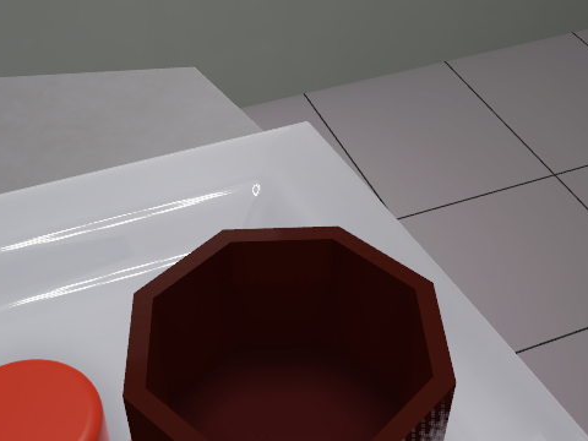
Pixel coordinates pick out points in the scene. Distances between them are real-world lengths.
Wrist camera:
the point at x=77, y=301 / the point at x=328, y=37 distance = 139.9 centimeters.
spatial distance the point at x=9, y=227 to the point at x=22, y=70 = 123.8 centimeters.
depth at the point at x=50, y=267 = 20.0 centimeters.
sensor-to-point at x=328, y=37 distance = 155.0 centimeters.
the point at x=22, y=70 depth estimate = 136.7 centimeters.
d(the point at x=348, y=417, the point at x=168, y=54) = 142.2 centimeters.
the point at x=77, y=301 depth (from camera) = 19.7 centimeters.
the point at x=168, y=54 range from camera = 144.8 centimeters.
